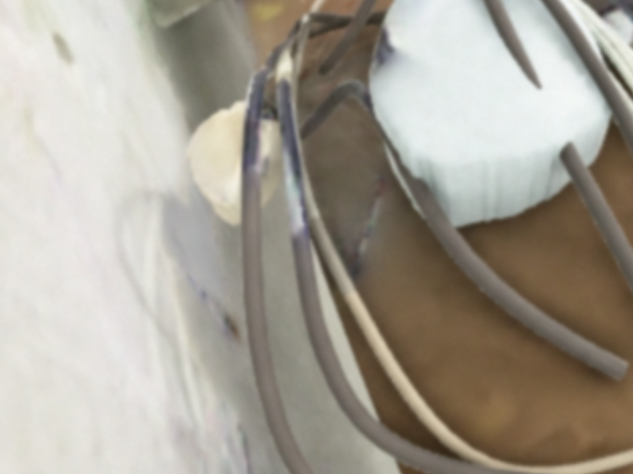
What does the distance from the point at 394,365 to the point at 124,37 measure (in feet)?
0.93

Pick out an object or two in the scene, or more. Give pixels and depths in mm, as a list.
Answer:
- cream wire (441,430): 159 mm

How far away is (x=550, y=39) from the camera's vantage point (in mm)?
172

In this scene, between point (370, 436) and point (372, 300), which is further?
point (372, 300)

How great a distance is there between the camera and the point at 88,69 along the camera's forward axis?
23.2cm

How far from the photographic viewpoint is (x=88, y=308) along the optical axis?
0.17m

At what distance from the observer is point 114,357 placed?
0.17 m

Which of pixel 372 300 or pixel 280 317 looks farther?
pixel 280 317

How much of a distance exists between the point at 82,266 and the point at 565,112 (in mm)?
200

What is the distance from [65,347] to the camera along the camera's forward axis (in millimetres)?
147

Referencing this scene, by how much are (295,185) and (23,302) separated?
116 millimetres

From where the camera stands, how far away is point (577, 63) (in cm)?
17.0

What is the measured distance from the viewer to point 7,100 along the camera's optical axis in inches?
6.08

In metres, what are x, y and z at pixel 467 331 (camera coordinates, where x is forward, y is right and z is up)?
(0.182, 0.060, -0.039)

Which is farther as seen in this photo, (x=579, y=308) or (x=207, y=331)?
(x=207, y=331)

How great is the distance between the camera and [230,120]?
24.0cm

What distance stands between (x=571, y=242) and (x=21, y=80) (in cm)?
24.6

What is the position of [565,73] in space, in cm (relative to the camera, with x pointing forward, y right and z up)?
(16.6, 10.2, 6.6)
